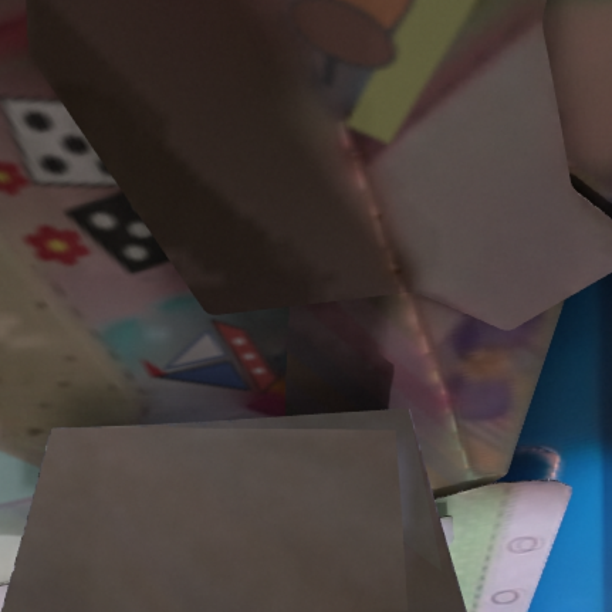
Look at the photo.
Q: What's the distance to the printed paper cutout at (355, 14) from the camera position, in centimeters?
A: 7.2 centimeters
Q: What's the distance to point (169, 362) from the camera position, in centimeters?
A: 11.5 centimeters
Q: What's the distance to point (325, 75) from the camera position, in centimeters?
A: 7.7 centimeters
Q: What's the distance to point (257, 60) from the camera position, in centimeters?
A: 7.6 centimeters
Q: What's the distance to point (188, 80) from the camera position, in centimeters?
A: 7.8 centimeters
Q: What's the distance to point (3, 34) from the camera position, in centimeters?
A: 7.4 centimeters
